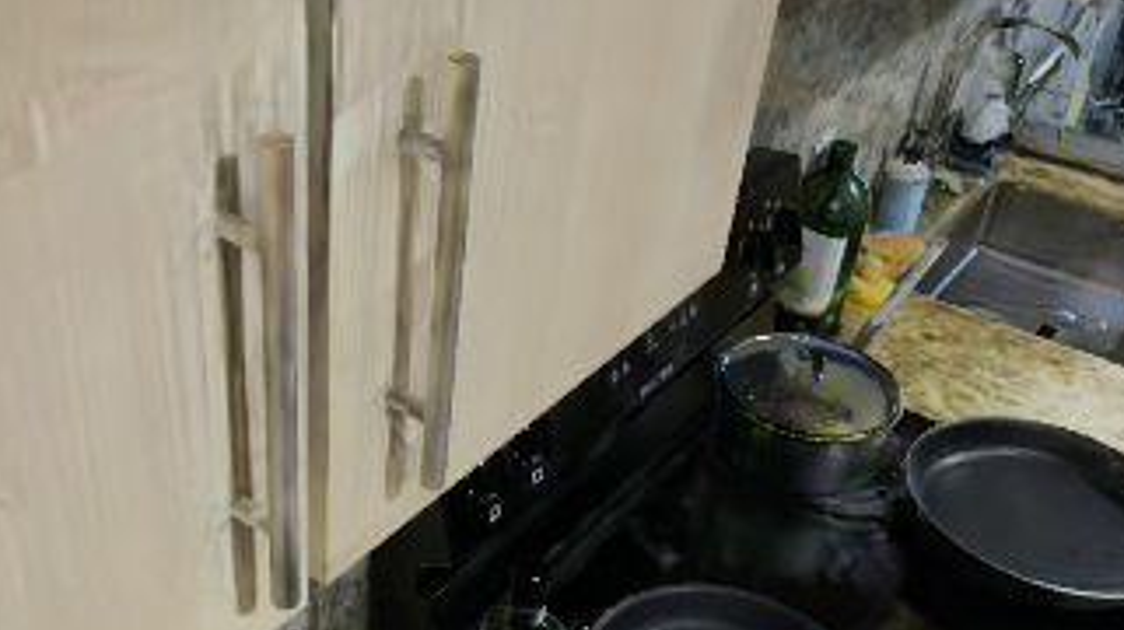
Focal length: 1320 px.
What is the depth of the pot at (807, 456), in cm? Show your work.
Actual size ≈ 20.4 cm
Edges: (707, 419), (881, 462)
Size in the image = √((881 - 707)² + (462 - 419)²) = 179 px
Depth = focal length × actual size / size in the image = 1320 × 20.4 / 179 = 150.4 cm
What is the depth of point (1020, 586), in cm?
139.2
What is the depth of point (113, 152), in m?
0.402
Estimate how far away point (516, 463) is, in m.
1.253
